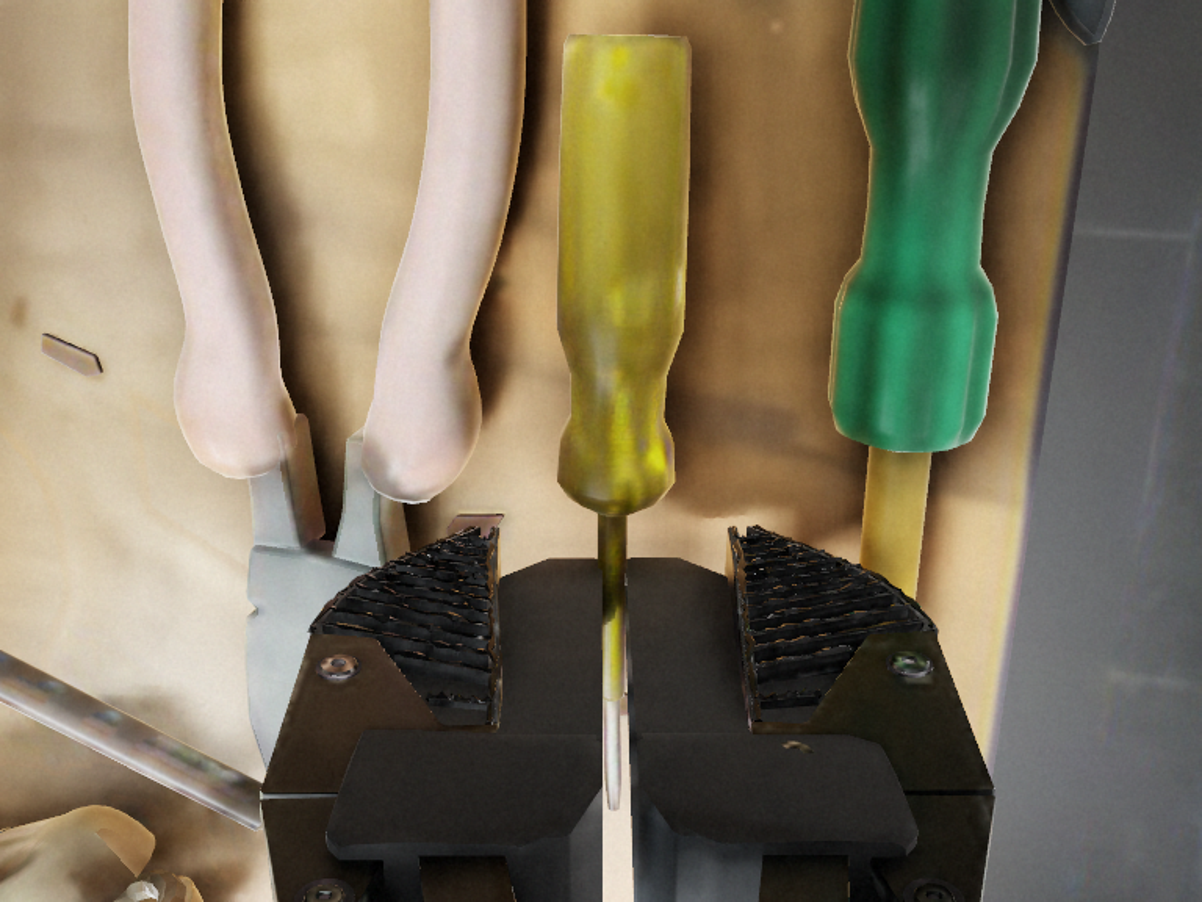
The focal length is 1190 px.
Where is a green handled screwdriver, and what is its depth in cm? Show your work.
Location: (938, 171)
Edges: (840, 287), (995, 301)
Apparent span = √((995 − 840)² + (301 − 287)²) = 156 px
Real span ≈ 2.2 cm
Distance = focal length × real span / apparent span = 1190 × 2.2 / 156 = 16.8 cm
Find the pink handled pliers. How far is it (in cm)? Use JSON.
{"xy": [183, 90], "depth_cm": 18.5}
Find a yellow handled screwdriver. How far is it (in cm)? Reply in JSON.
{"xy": [618, 113], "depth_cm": 15.9}
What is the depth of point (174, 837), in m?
0.258
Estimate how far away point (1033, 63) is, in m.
0.156
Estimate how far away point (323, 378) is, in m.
0.212
